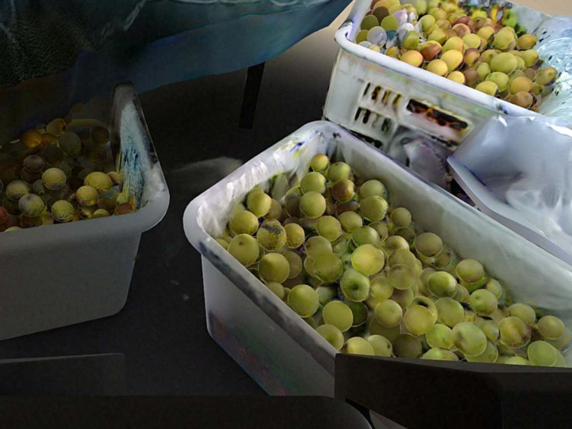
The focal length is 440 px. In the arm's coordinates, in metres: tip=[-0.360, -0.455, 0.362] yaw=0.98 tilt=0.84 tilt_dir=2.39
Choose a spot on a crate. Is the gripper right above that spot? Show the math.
Crate: pixel (32, 278)
Spot straight below the gripper: below the picture
Error right in the picture ~ -0.185 m
Error up in the picture ~ 0.218 m
Picture right, in the arm's axes = (cos(yaw), sin(yaw)) = (cos(0.98), sin(0.98)) = (0.557, 0.830)
Picture up, in the arm's axes = (-sin(yaw), cos(yaw)) = (-0.830, 0.557)
Move = error right * picture right + error up * picture up = -0.185 * (0.557, 0.830) + 0.218 * (-0.830, 0.557) = (-0.284, -0.032) m
Target = tip + move = (-0.360, -0.455) + (-0.284, -0.032) = (-0.644, -0.487) m
Length of the move = sqrt((-0.284)**2 + (-0.032)**2) = 0.286 m
Lined up (within 0.02 m)? 0.286 >= 0.02, so no
